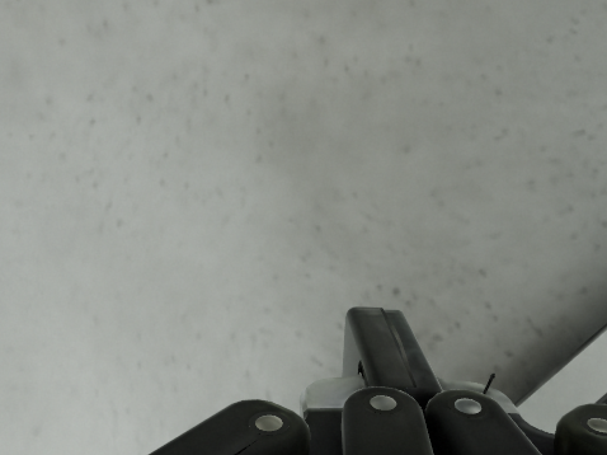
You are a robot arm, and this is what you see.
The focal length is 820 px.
Tell me the along-axis distance from the gripper's tips to the spot at pixel (560, 268). Roughly is fine. -> 8 cm
How far ahead, along the approach direction, is the spot at pixel (577, 353) from the gripper fingers? Roughly is fine. -> 5 cm
what in-plane offset gets the end effector aligned with the spot at pixel (577, 353) in the wrist cam view
Roughly is fine. -> right by 7 cm / down by 3 cm
How far left or right should I steer the arm to line up with the spot at pixel (560, 268)? Roughly is fine. -> right by 7 cm
